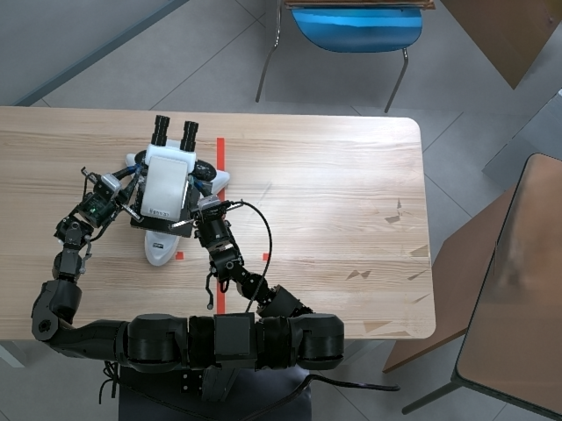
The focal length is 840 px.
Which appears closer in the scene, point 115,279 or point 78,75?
point 115,279

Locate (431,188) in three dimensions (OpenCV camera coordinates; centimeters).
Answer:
(54.7, -8.1, 305.4)

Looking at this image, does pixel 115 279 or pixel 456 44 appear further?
pixel 456 44

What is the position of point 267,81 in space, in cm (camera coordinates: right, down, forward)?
(-5.0, -47.9, 310.5)

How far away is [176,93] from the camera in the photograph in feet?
9.985

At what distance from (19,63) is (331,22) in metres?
1.017

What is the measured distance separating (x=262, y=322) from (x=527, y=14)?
2.041 meters

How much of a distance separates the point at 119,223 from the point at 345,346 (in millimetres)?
1053

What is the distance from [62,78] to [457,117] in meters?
1.450

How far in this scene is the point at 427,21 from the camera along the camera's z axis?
3.277 metres

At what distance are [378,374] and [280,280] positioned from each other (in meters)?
0.872

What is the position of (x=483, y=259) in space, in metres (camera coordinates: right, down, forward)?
(0.567, 0.137, 2.355)

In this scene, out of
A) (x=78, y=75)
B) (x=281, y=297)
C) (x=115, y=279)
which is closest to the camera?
(x=281, y=297)

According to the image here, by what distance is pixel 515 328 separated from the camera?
211.7cm

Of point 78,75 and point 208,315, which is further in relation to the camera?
point 78,75

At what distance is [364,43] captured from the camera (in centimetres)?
275.0

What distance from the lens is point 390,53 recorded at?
10.529 feet

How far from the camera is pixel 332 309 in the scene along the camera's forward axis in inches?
82.21

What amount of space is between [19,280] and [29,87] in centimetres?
106.5

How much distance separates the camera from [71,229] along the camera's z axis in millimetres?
1695

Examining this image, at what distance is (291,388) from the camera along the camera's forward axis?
2.233 meters

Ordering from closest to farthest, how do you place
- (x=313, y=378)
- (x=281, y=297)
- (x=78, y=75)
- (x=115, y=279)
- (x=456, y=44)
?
(x=281, y=297)
(x=115, y=279)
(x=313, y=378)
(x=78, y=75)
(x=456, y=44)

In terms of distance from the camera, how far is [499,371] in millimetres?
2071
